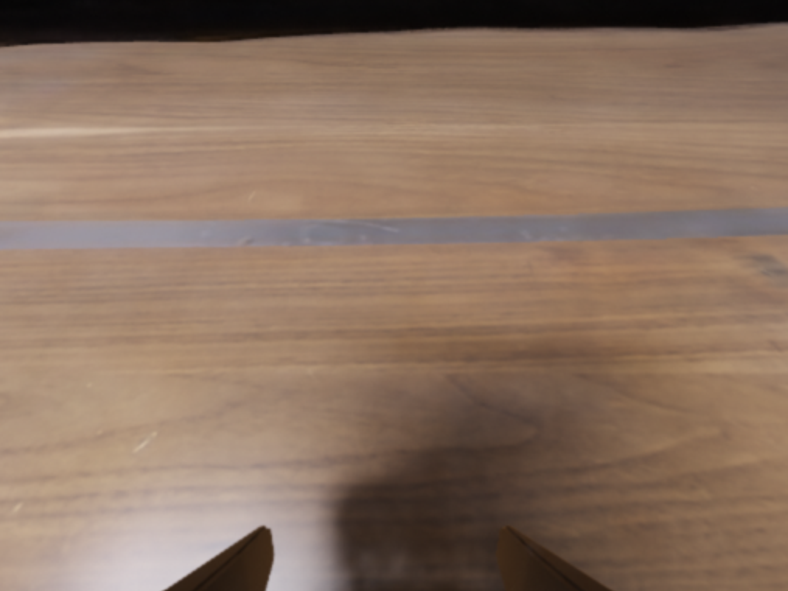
Relative to the gripper, how far over to the left or right is the point at (14,470)? In cm, please. Roughly is fine. left by 14 cm
Are my finger tips less than 25 cm off from the point at (251,55)? True or false? false
How far from the tips of my gripper is the point at (53,75)? In cm, please. Roughly is fine. ~42 cm
How far must the end effector move forward until its tips are level with the point at (14,470)? In cm, please. Roughly is fine. ~3 cm
